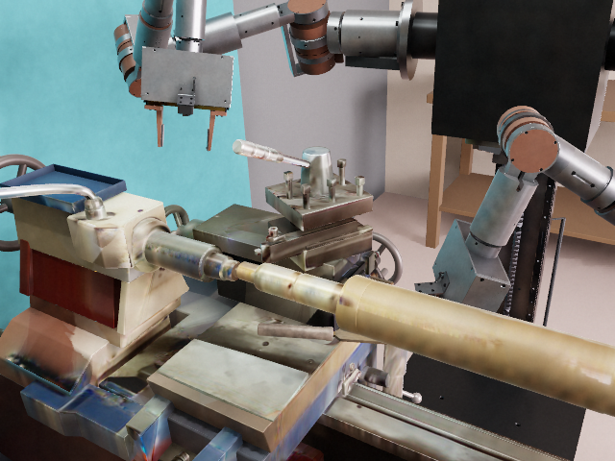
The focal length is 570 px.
From the camera, the tool post lever @ (313,158) is more distant than the metal lathe shaft @ (318,291) by 148 millimeters.
The depth gap between the silver lever @ (15,191) and the farther handwheel @ (398,263) is 462 millimeters.
Depth-wise, of the cylinder workpiece @ (365,315) and the flat grey metal plate @ (226,375), the nearer is the cylinder workpiece.
